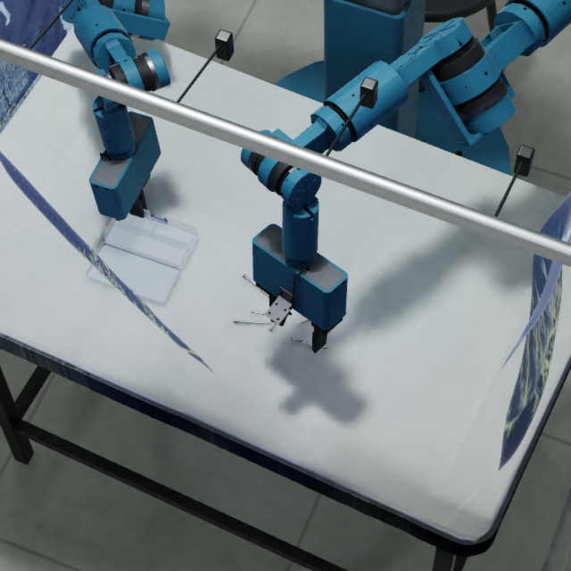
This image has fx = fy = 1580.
### Distance of the spot at pixel [226, 452] from the lens?
approximately 3.1 m

### Estimate the true distance between the spot at pixel [142, 351] and the spot at pixel [416, 195].
approximately 1.1 m

### Next: the spot at pixel [525, 479] or the spot at pixel [416, 195], which is closer to the camera?
the spot at pixel [416, 195]

### Checking: how far is the spot at pixel [475, 437] from my camera right now?
approximately 2.3 m

### How far is the spot at pixel [307, 370] from the spot at pixel [475, 437]?
approximately 0.3 m

### Check whether the distance from the camera to the spot at pixel [435, 292] exceeds 1.9 m. True or false?
true

